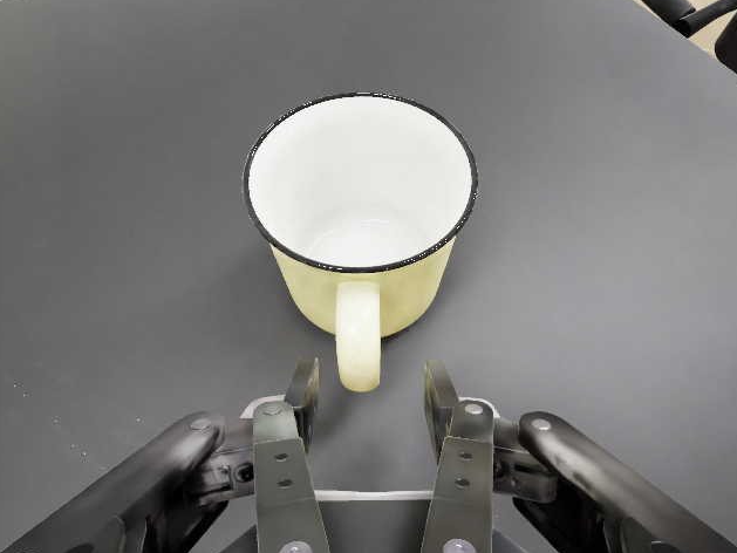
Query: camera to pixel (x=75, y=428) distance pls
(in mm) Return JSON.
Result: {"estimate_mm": 222}
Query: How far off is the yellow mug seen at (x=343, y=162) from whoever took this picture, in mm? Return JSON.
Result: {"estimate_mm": 238}
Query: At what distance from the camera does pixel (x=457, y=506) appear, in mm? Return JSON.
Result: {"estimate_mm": 83}
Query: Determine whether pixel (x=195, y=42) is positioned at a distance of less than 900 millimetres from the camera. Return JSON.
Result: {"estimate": true}
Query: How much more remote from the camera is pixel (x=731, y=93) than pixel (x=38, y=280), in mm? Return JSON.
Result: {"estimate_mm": 72}
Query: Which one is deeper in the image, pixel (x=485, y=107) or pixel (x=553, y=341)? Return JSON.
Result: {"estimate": "pixel (x=485, y=107)"}
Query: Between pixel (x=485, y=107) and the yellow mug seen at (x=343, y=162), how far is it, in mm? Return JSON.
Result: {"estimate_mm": 147}
